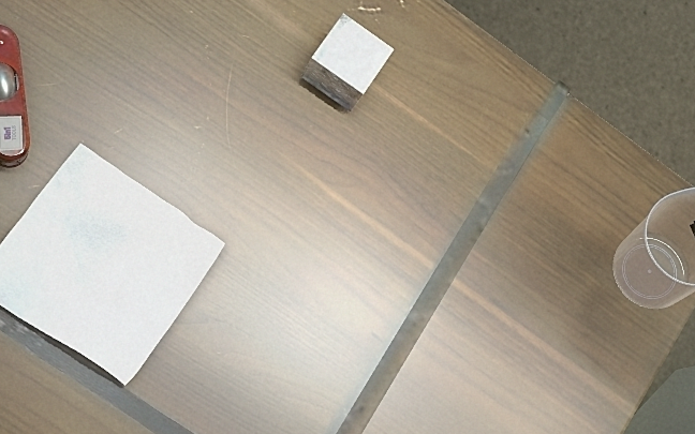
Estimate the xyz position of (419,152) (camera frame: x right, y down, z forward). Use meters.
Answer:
(0.065, -0.058, 1.122)

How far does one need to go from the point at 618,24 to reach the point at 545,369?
123.6 cm

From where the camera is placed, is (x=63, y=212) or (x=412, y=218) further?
(x=412, y=218)

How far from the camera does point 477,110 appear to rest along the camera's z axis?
3.751ft

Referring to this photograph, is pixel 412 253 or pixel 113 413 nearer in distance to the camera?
pixel 113 413

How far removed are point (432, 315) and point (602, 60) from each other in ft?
3.952

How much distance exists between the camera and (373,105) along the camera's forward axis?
3.680 ft

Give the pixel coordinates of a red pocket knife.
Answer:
(0,68)

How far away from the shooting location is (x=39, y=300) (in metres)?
1.014

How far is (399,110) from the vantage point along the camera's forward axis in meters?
1.126

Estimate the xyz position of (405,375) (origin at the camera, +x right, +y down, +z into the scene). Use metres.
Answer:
(0.051, 0.137, 1.073)

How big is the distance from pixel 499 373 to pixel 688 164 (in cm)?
119.7

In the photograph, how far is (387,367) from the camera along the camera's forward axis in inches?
42.17

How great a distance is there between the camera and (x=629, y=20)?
220.7 centimetres

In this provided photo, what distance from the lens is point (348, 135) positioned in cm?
111.0

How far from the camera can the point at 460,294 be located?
43.33 inches

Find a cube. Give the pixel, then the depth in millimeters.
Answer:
(346, 66), 1069 millimeters

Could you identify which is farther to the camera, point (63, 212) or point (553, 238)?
point (553, 238)

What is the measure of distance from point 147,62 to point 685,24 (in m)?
1.406

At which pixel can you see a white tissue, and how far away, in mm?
(109, 289), 1032 mm
